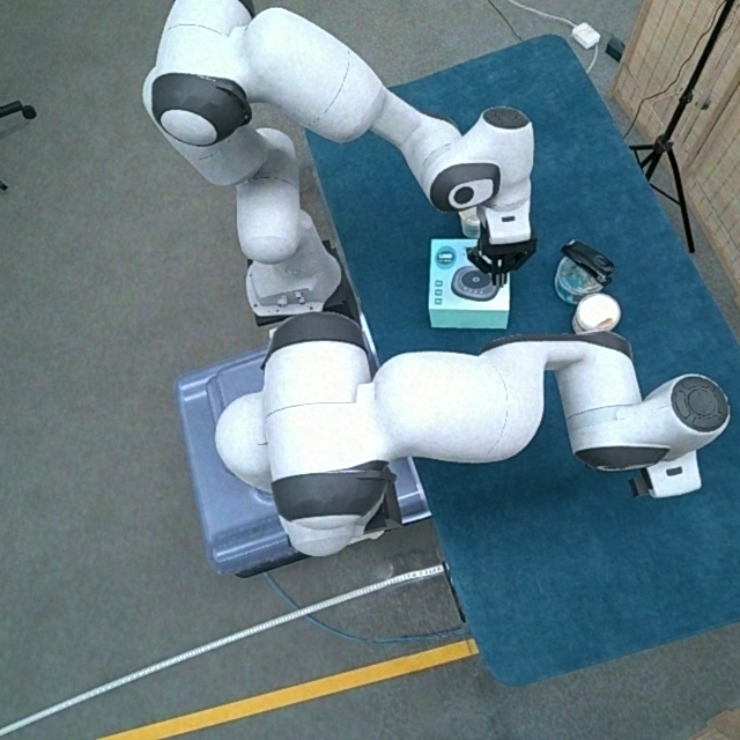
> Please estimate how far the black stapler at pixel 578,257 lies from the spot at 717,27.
0.72 m or so.
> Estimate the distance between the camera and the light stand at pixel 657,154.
Somewhere near 1.84 m.
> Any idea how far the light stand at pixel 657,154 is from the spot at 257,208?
That's roughly 1.42 m.
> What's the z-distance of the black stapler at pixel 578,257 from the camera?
Approximately 1.22 m.
